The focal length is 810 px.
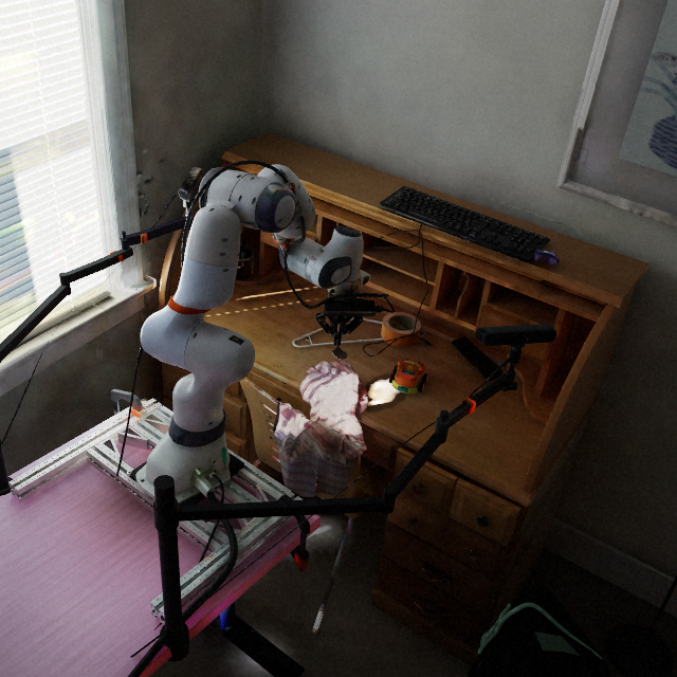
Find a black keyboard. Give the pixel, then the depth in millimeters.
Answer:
[515,237], 2111 millimeters

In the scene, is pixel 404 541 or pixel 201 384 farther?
pixel 404 541

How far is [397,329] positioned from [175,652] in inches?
45.87

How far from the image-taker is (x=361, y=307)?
2088 millimetres

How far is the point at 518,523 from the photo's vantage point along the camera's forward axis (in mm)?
2049

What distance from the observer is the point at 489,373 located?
231.2 centimetres

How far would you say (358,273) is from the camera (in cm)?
210.3

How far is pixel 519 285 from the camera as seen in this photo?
6.756ft

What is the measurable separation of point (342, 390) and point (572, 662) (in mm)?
896

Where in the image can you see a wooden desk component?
(588, 309)

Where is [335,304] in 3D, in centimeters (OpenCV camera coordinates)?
(-0.7, -8.8, 208.2)

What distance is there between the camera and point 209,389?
170.7cm

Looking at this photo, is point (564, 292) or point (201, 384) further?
point (564, 292)

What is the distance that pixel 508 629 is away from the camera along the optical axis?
6.603 feet

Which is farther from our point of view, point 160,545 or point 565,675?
point 565,675

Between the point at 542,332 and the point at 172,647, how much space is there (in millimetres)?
956

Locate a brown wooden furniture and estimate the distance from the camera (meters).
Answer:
(419,572), 2.332 meters

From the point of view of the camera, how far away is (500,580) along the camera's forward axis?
2.181 meters

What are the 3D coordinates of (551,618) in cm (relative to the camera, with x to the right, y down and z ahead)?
(53.3, 70.0, 202.6)

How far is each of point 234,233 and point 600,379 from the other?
1161 mm
